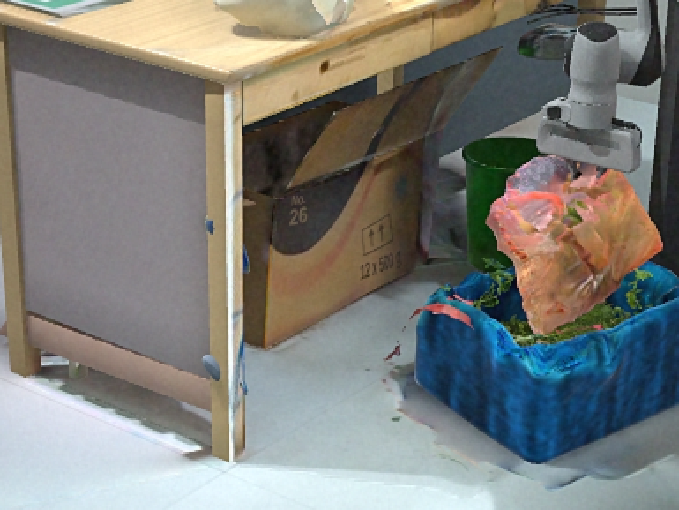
### Any idea how far the spot at (552,309) is from the brown cardboard box at (332,200)? Use a full sentence.
The Euclidean distance from the spot at (552,309) to the brown cardboard box at (332,200) measures 62 cm.

### From the camera, how far is the brown cardboard box at (332,200)? Use a full sentence.
The distance from the camera to the brown cardboard box at (332,200) is 377 cm.

### What is the distance between the camera and the spot at (503,156)? Use a full sentence.
The z-distance from the camera to the spot at (503,156) is 420 cm.

### What distance separates the spot at (565,283) from the camera? Use a full sentence.
In this image, the depth of the spot at (565,283) is roughly 332 cm.

